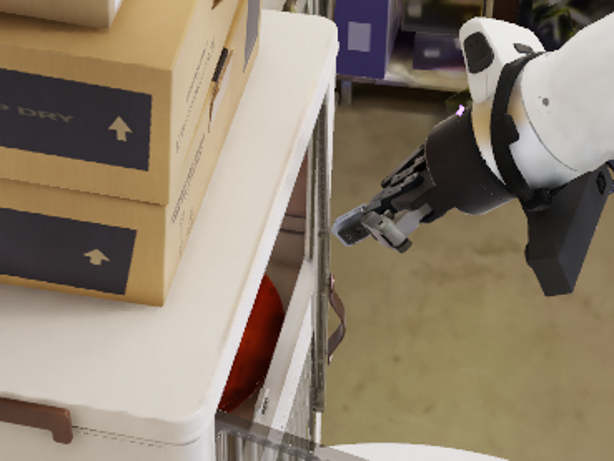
Question: I need to know which of point (208,300) and point (358,446) is farther from the camera.
Options: point (208,300) | point (358,446)
Answer: point (358,446)

Question: How far does point (549,77) lie from the point of view of this shot?
Options: 107.4 centimetres | 216.8 centimetres
Answer: 107.4 centimetres

Question: Check whether the distance from the camera to point (173,436) is below 230 centimetres.
Options: Yes | No
Answer: Yes

